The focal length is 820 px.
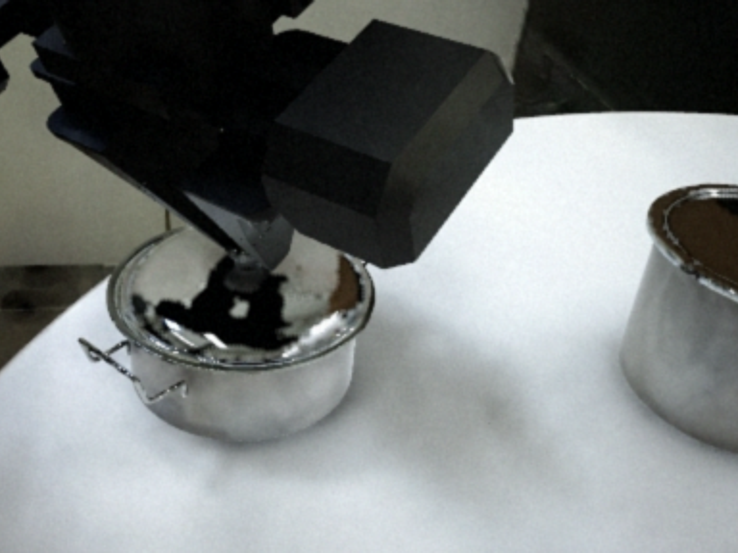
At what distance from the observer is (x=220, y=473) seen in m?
0.28

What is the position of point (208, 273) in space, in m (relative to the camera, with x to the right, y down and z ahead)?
(-0.058, -0.001, 0.295)

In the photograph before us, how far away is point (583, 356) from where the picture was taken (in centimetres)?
35.4

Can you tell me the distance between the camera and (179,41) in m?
0.20

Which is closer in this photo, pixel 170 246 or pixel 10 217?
pixel 170 246

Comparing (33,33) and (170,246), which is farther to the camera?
(170,246)

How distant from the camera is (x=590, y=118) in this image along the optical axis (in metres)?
0.59

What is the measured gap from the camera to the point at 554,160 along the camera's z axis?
0.52 m

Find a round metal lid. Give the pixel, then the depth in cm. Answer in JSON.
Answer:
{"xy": [690, 231], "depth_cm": 31.2}

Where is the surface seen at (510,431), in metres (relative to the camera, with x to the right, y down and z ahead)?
(0.053, 0.059, 0.311)

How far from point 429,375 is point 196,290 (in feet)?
0.34

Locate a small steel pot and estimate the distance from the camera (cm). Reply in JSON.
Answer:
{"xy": [283, 394], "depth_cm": 28.3}

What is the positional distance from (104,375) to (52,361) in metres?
0.02

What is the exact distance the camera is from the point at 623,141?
1.826 feet

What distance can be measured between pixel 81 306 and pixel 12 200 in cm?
115.9

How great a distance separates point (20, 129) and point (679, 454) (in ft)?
4.15

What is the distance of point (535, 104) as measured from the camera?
1.22m

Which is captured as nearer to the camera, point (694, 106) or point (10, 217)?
point (694, 106)

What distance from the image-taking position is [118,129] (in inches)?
9.76
